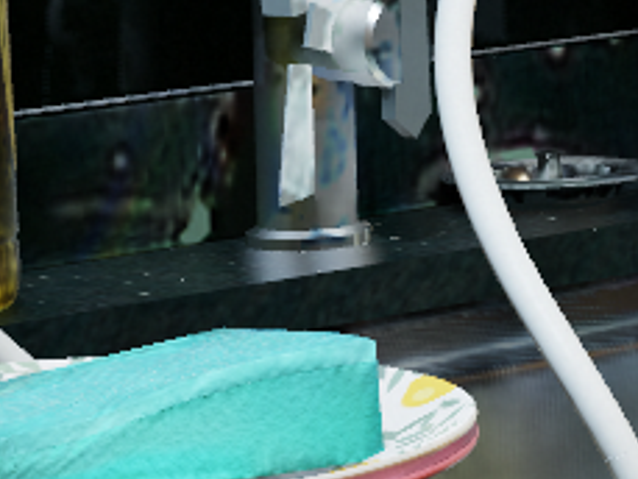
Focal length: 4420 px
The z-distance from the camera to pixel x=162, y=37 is 5 feet.
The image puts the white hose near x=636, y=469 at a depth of 4 feet.
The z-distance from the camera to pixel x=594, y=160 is 5 feet.
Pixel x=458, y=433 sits 3 feet from the camera.
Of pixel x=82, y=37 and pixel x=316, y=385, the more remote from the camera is pixel x=82, y=37.
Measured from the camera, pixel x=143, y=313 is 5 feet away.
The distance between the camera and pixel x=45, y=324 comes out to 4 feet.
